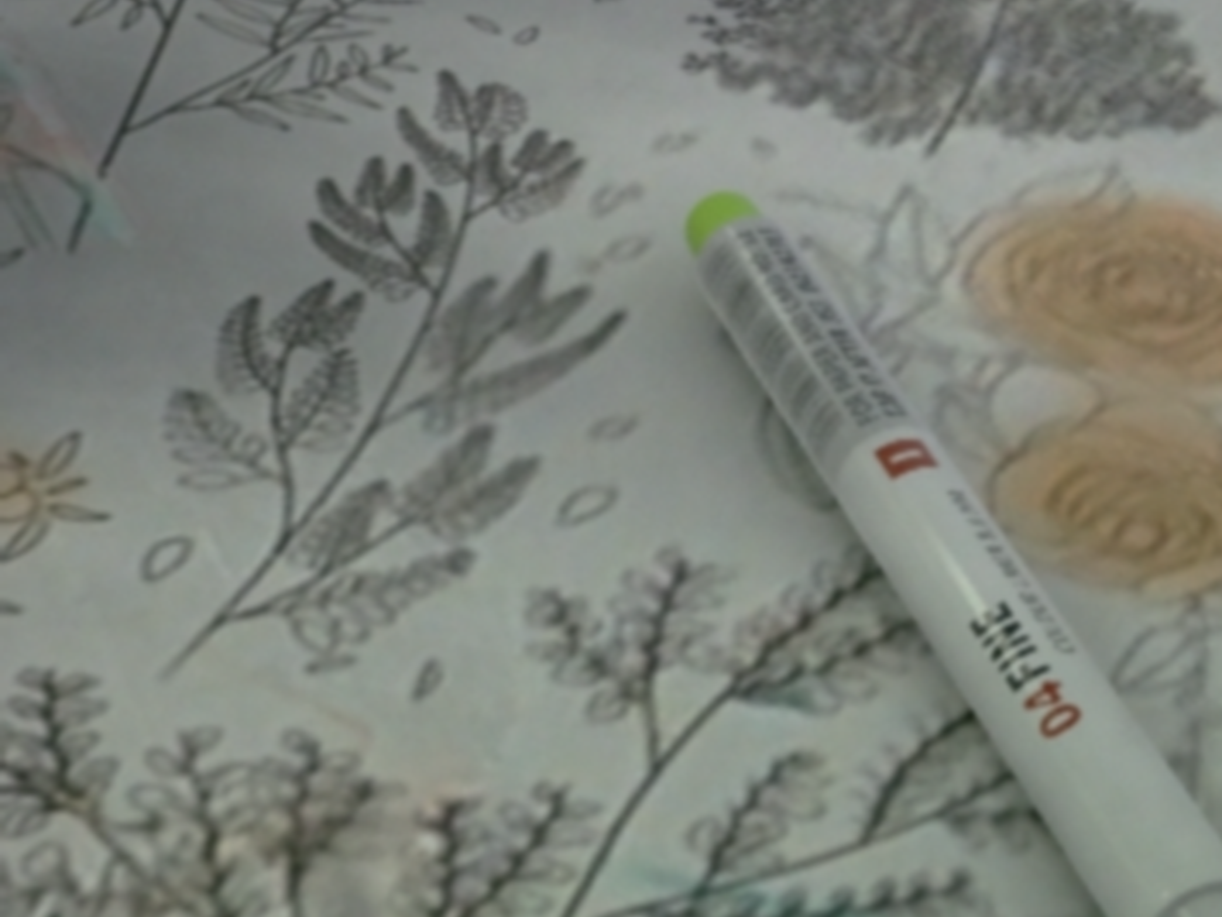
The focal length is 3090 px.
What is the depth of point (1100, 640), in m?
0.27
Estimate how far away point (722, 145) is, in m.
0.34
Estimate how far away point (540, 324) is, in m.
0.30
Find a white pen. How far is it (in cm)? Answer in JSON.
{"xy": [760, 279], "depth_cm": 29.4}
